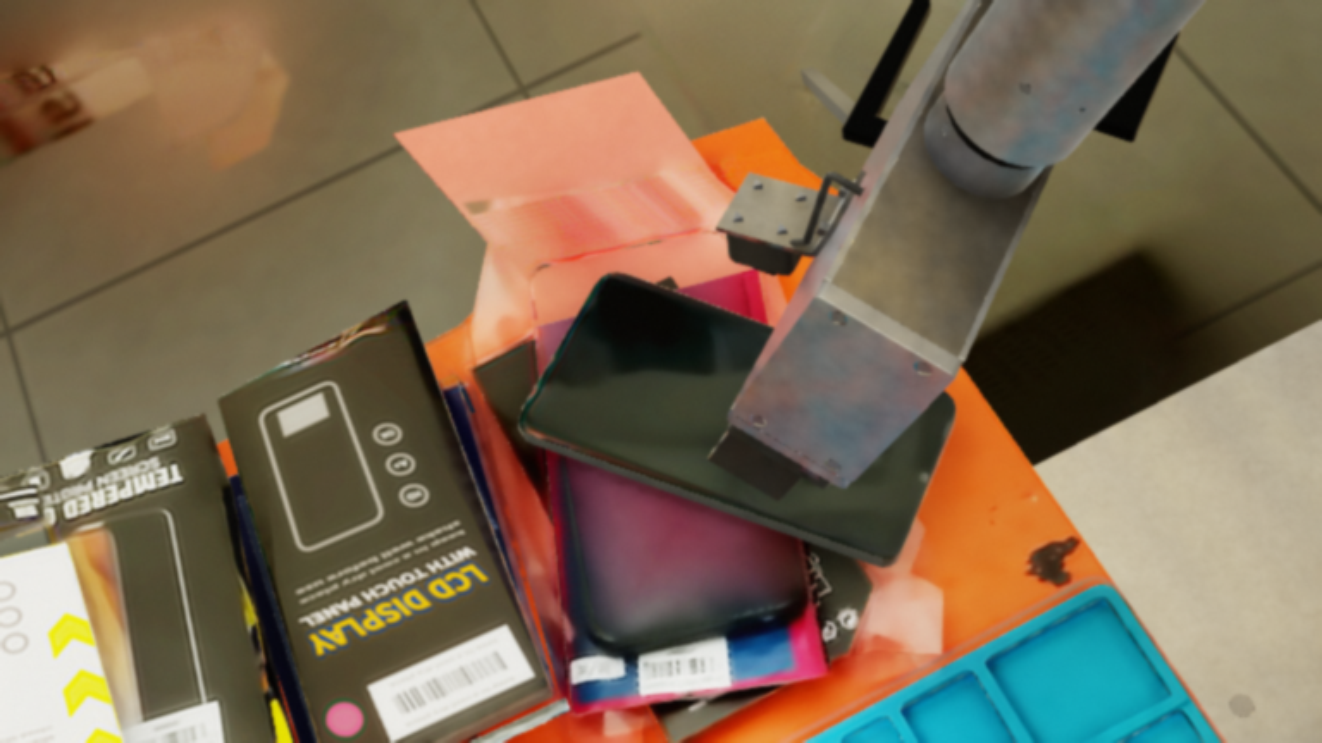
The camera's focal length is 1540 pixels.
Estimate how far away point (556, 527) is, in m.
0.597
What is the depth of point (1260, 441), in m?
0.899
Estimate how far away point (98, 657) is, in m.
0.501
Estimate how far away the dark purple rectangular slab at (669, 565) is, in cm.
58.7
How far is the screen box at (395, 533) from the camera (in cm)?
54.5
